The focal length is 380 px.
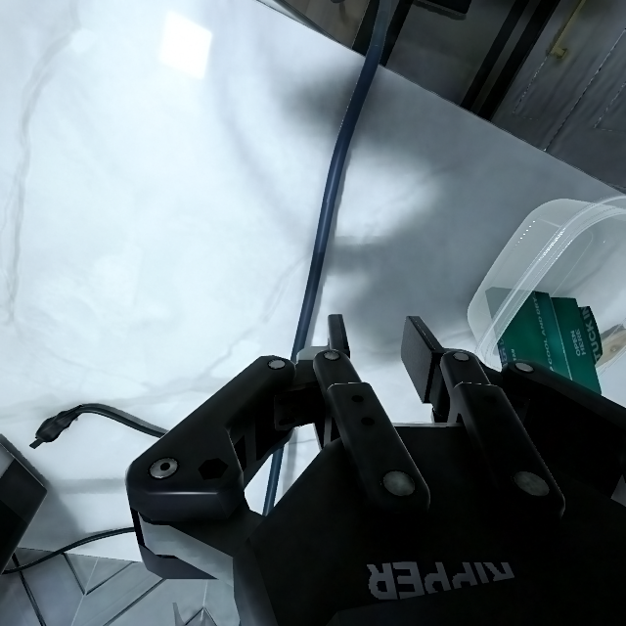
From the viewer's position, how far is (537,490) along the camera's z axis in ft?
0.228

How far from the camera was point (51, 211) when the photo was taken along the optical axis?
0.267 m

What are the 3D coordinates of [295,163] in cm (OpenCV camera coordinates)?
(-1.2, -10.4, 26.2)

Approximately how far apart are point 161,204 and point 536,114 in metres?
0.892

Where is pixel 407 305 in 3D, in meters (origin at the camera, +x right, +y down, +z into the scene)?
(0.083, -0.006, 0.329)

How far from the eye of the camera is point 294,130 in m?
0.251

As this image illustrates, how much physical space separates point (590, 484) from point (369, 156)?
0.743ft

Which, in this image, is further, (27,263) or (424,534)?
(27,263)

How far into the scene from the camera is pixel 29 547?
0.481 meters

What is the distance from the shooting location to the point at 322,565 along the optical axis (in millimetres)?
62

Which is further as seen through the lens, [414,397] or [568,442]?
[414,397]

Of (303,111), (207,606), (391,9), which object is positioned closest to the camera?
(303,111)

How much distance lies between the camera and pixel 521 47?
100.4 centimetres

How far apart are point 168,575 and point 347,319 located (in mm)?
263

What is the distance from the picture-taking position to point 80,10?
212 mm

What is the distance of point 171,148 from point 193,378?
201 millimetres

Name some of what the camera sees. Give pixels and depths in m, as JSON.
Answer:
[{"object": "power cable", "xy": [371, 68], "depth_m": 0.223}, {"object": "black power cord", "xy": [56, 424], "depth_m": 0.354}]

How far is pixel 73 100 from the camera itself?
234mm
